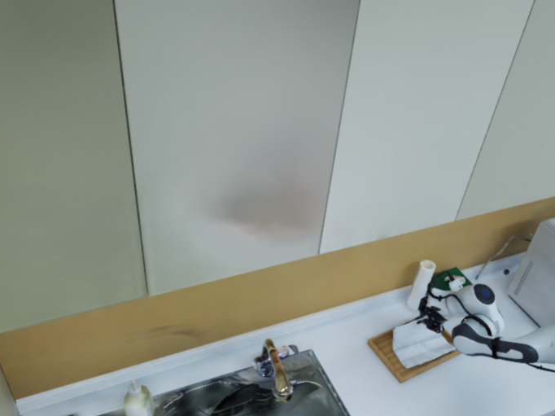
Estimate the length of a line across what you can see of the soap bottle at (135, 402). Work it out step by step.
Real size ≈ 8.6 cm
Opposite edges: (123, 405), (152, 400)
Apparent size = sqrt((152 - 123)^2 + (405 - 400)^2) = 29 px
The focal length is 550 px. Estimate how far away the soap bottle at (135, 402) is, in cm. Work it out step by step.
Depth = focal length * real size / apparent size = 550 * 8.6 / 29 = 163.1 cm
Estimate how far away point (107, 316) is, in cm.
159.9
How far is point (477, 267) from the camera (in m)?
2.279
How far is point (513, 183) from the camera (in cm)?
146.9
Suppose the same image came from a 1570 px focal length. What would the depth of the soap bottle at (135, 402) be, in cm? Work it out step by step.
Depth = focal length * real size / apparent size = 1570 * 8.6 / 29 = 465.6 cm
